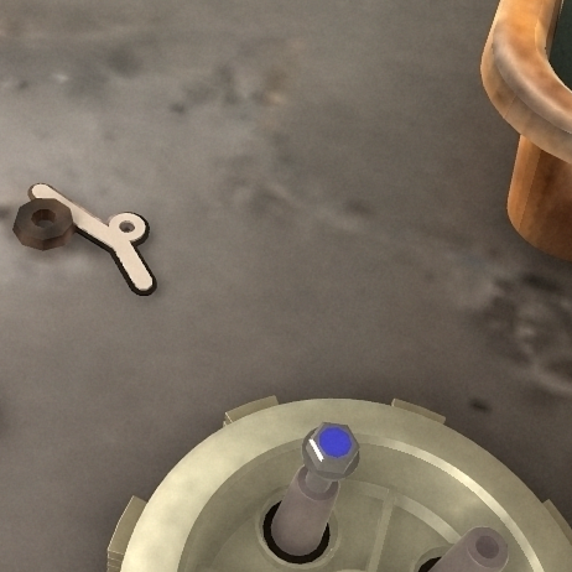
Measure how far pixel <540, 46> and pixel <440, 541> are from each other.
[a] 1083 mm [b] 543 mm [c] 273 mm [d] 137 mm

d

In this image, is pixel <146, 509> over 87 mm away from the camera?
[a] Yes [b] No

a

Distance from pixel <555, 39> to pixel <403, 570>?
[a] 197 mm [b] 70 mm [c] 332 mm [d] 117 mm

a

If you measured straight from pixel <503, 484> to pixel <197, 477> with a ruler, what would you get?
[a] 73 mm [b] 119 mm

a

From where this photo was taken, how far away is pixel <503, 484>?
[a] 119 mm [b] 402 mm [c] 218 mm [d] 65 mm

c

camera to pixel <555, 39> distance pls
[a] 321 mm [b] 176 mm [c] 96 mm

a

